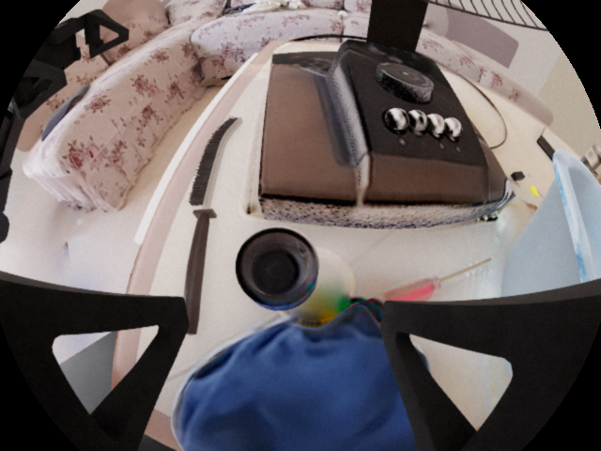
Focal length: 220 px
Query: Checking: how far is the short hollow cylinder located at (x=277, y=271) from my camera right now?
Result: The short hollow cylinder located at (x=277, y=271) sits about 14.4 centimetres away.
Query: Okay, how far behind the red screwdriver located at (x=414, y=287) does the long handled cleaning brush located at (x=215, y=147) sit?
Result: About 7.2 centimetres further away.
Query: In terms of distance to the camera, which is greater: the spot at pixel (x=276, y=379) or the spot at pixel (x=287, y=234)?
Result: Probably the spot at pixel (x=287, y=234).
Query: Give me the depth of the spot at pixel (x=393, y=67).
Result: The depth is 15.1 centimetres.
